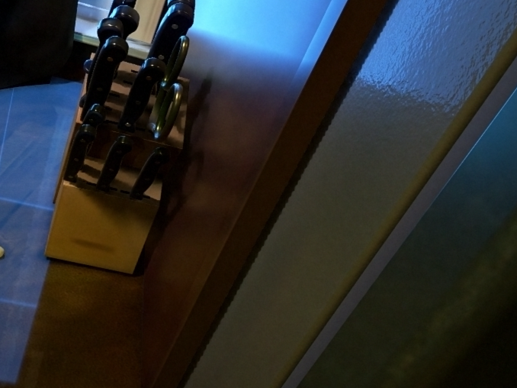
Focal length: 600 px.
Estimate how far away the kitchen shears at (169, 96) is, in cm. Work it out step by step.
Physical size ≈ 9.4 cm
Edge pixels: (155, 140), (189, 40)
Apparent size = √((189 - 155)² + (140 - 40)²) = 106 px
Distance from the camera = focal length · physical size / apparent size = 600 · 9.4 / 106 = 53.2 cm
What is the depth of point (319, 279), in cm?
34.3
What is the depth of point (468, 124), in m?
0.259
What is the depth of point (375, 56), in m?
0.344
